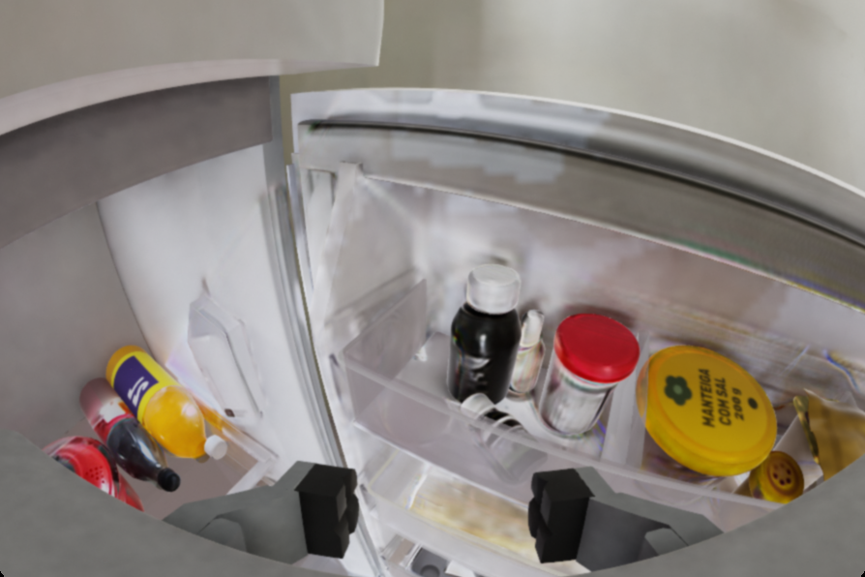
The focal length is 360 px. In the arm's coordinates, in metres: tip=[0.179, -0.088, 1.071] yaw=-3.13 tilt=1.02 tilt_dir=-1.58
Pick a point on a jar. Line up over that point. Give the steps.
Jar: at (578, 407)
Where the gripper would land: below the image
Error right in the image ≈ 0.083 m
Error up in the image ≈ 0.096 m
Image right, in the arm's axes = (cos(yaw), sin(yaw)) = (cos(-3.13), sin(-3.13)) = (-1.000, -0.012)
Image up, in the arm's axes = (-sin(yaw), cos(yaw)) = (0.012, -1.000)
Move = error right × image right + error up × image up = 0.083 × (-1.000, -0.012) + 0.096 × (0.012, -1.000) = (-0.082, -0.097) m
Target = tip + move = (0.179, -0.088) + (-0.082, -0.097) = (0.097, -0.185) m
Distance to move = √((-0.082)² + (-0.097)²) = 0.127 m
Lined up before the move (within 0.02 m)? 0.127 ≥ 0.02, so no
